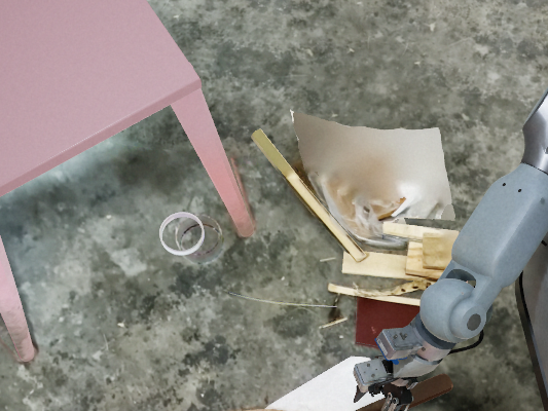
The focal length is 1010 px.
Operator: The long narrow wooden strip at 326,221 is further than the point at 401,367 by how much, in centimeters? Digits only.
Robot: 33
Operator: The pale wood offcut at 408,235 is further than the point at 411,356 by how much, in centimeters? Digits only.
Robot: 33
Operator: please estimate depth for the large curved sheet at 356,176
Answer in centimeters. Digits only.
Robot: 192
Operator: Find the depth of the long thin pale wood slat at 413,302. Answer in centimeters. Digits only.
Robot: 185
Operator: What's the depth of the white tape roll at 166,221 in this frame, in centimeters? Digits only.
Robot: 192
